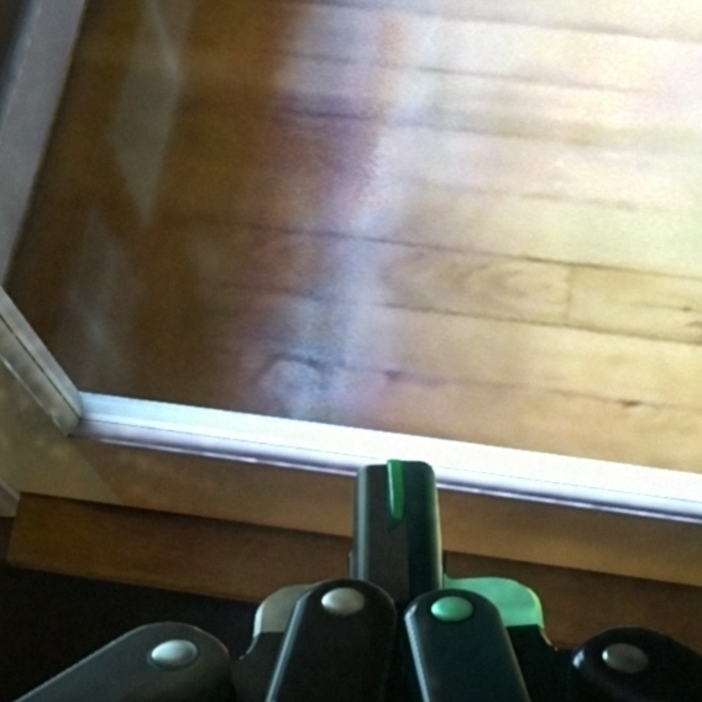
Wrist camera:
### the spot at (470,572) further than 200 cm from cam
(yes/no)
No

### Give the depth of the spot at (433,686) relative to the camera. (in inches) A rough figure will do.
6 in

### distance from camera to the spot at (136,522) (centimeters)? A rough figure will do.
119 cm

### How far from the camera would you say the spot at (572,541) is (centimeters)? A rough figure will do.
105 cm

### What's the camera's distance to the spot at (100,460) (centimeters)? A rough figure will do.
104 cm

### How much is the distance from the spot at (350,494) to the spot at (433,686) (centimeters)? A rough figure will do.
88 cm

